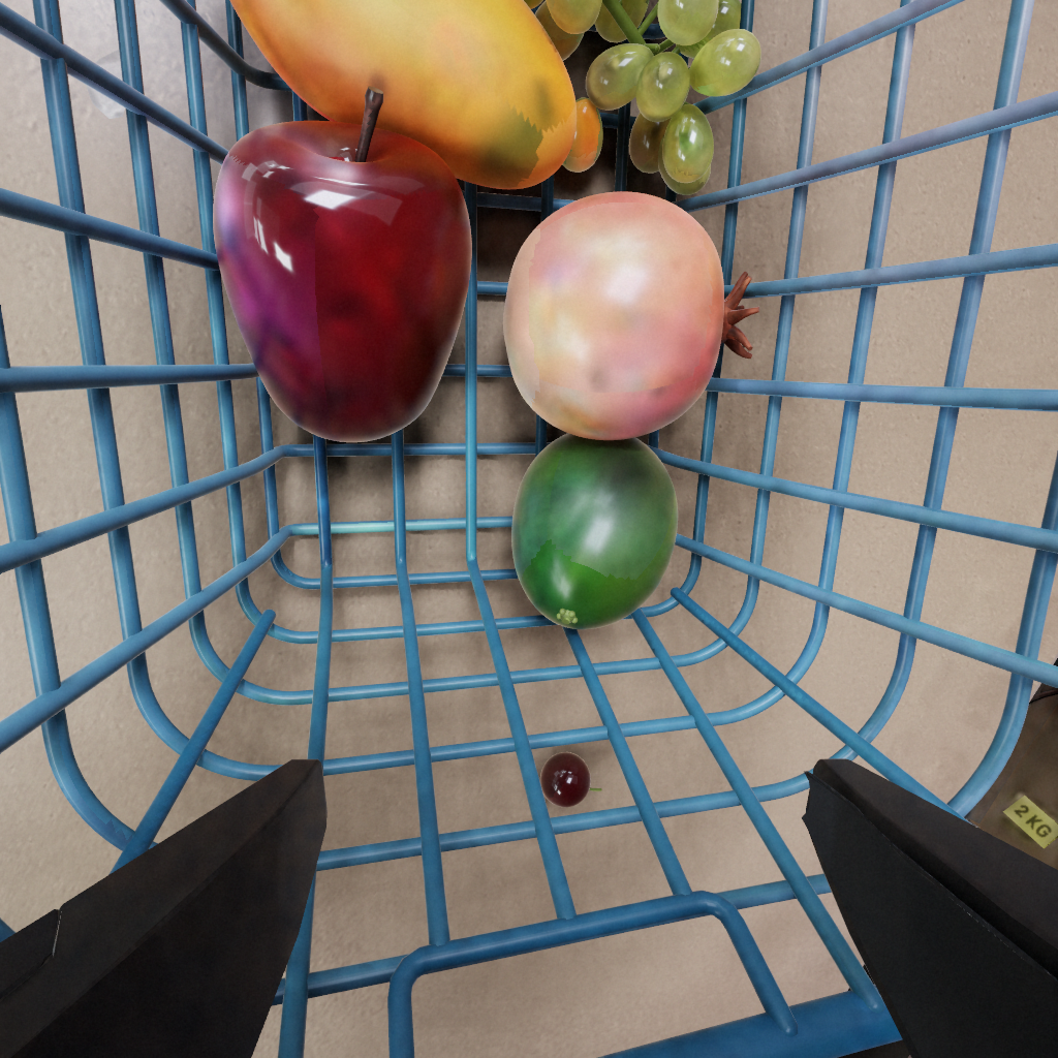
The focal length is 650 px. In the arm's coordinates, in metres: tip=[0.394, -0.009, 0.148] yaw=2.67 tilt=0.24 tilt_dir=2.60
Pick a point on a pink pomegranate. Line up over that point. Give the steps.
Pink pomegranate: at (648, 343)
Spot straight below the gripper: (435, 515)
Gap right in the image ≈ 0.054 m
Gap up in the image ≈ 0.064 m
Image right, in the arm's axes = (cos(yaw), sin(yaw)) = (cos(2.67), sin(2.67)) = (-0.891, 0.454)
Image up, in the arm's axes = (-sin(yaw), cos(yaw)) = (-0.454, -0.891)
Move = gap right · image right + gap up · image up = 0.054 · (-0.891, 0.454) + 0.064 · (-0.454, -0.891) = (-0.077, -0.033) m
New position = tip + move = (0.394, -0.009) + (-0.077, -0.033) = (0.317, -0.042) m
Length of the move = √((-0.077)² + (-0.033)²) = 0.084 m
Lined up before the move (within 0.02 m)? 0.084 ≥ 0.02, so no
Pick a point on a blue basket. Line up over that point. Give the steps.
Blue basket: at (841, 1012)
Spot straight below the gripper: (435, 515)
Gap right in the image ≈ 0.061 m
Gap up in the image ≈ -0.067 m
Image right, in the arm's axes = (cos(yaw), sin(yaw)) = (cos(2.67), sin(2.67)) = (-0.891, 0.454)
Image up, in the arm's axes = (-sin(yaw), cos(yaw)) = (-0.454, -0.891)
Move = gap right · image right + gap up · image up = 0.061 · (-0.891, 0.454) + (-0.067) · (-0.454, -0.891) = (-0.024, 0.087) m
New position = tip + move = (0.394, -0.009) + (-0.024, 0.087) = (0.370, 0.078) m
Length of the move = √((-0.024)² + 0.087²) = 0.090 m
Lined up before the move (within 0.02 m)? 0.090 ≥ 0.02, so no
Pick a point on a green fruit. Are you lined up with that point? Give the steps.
Green fruit: at (579, 559)
Spot straight below the gripper: (435, 515)
Gap right in the image ≈ 0.037 m
Gap up in the image ≈ 0.001 m
Image right, in the arm's axes = (cos(yaw), sin(yaw)) = (cos(2.67), sin(2.67)) = (-0.891, 0.454)
Image up, in the arm's axes = (-sin(yaw), cos(yaw)) = (-0.454, -0.891)
Move = gap right · image right + gap up · image up = 0.037 · (-0.891, 0.454) + 0.001 · (-0.454, -0.891) = (-0.033, 0.016) m
New position = tip + move = (0.394, -0.009) + (-0.033, 0.016) = (0.361, 0.007) m
Length of the move = √((-0.033)² + 0.016²) = 0.037 m
Lined up (within 0.02 m)? 0.037 ≥ 0.02, so no
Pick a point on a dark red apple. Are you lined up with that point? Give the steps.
Dark red apple: at (310, 226)
Spot straight below the gripper: (435, 515)
Gap right in the image ≈ -0.035 m
Gap up in the image ≈ 0.090 m
Image right, in the arm's axes = (cos(yaw), sin(yaw)) = (cos(2.67), sin(2.67)) = (-0.891, 0.454)
Image up, in the arm's axes = (-sin(yaw), cos(yaw)) = (-0.454, -0.891)
Move = gap right · image right + gap up · image up = -0.035 · (-0.891, 0.454) + 0.090 · (-0.454, -0.891) = (-0.010, -0.096) m
New position = tip + move = (0.394, -0.009) + (-0.010, -0.096) = (0.384, -0.105) m
Length of the move = √((-0.010)² + (-0.096)²) = 0.097 m
Lined up (within 0.02 m)? 0.097 ≥ 0.02, so no
